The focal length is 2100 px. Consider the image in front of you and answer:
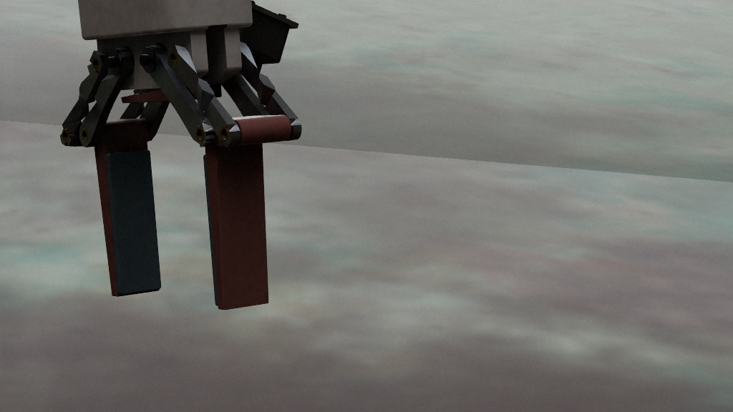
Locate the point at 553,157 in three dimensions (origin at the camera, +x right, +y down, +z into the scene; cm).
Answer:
(16.1, -4.2, 180.4)

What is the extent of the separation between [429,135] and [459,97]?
168 millimetres

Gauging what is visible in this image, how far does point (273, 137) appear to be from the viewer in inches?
31.11

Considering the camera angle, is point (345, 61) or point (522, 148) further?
point (345, 61)

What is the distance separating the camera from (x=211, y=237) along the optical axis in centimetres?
81.0

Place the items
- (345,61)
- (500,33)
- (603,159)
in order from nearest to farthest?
(603,159)
(345,61)
(500,33)

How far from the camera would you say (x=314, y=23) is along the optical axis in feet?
7.54

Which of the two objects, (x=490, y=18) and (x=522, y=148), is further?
(x=490, y=18)

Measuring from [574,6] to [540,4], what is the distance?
1.76 inches

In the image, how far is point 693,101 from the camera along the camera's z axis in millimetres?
2081

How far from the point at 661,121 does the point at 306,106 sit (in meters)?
0.34

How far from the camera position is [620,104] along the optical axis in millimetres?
2035

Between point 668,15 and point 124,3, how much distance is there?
1.79 m

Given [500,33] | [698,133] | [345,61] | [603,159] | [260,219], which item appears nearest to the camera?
[260,219]

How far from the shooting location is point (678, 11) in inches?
101.96

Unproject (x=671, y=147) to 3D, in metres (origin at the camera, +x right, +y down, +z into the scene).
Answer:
(0.274, -0.052, 1.879)

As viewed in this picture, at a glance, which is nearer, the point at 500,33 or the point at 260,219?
the point at 260,219

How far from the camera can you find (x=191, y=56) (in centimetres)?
80.6

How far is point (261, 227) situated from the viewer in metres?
0.81

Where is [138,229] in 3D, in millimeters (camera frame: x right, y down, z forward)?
(-96, 10, 882)

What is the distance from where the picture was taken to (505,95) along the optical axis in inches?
79.85

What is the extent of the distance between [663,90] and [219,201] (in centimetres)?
136.9

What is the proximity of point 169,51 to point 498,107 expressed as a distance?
1.18 m
